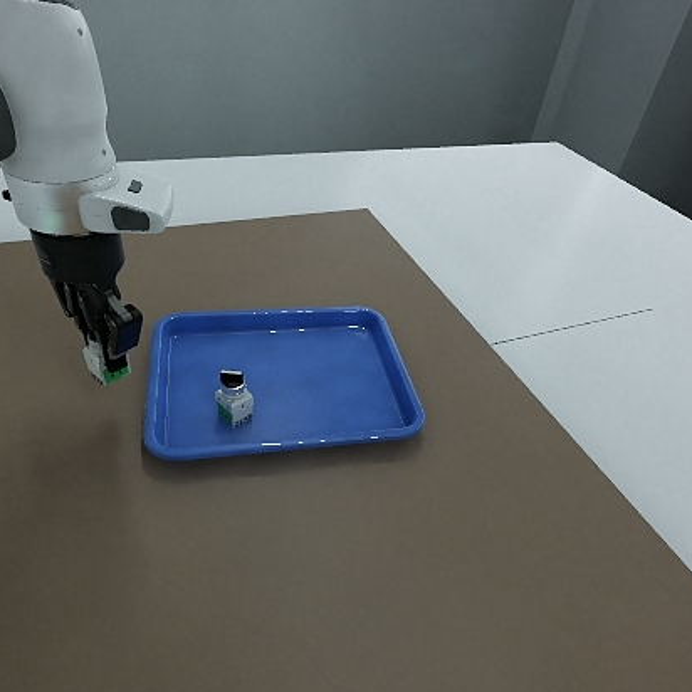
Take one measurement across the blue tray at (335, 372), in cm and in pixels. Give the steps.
Physical size ≈ 33.0 cm
Edges: (148, 388), (407, 373)
Size in pixels = √((407 − 148)² + (388 − 373)²) = 259 px
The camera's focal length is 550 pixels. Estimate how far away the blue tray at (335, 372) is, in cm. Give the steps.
Depth = focal length × physical size / size in pixels = 550 × 33.0 / 259 = 70.1 cm
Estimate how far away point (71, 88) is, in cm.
40.5
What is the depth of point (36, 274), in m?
0.857
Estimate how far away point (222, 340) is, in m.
0.787
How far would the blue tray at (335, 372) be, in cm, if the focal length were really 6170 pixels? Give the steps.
Depth = focal length × physical size / size in pixels = 6170 × 33.0 / 259 = 786.1 cm
